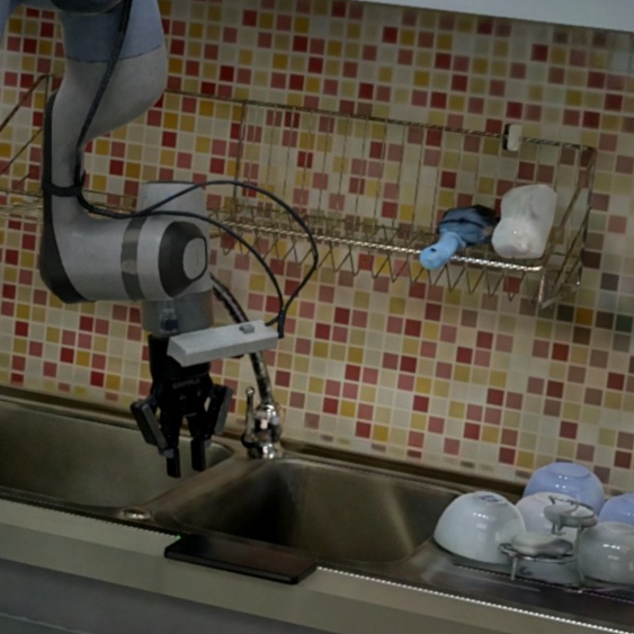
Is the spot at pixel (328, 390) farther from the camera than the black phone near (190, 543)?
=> Yes
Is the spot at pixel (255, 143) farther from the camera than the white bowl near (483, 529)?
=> Yes
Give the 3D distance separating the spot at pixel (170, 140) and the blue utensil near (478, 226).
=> 0.49 m
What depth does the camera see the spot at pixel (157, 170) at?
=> 2.72 m
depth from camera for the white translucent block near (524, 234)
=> 2.36 m
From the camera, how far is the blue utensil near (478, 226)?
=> 2.45 m
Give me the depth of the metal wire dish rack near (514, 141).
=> 2.52 m
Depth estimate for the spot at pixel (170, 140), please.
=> 2.70 m
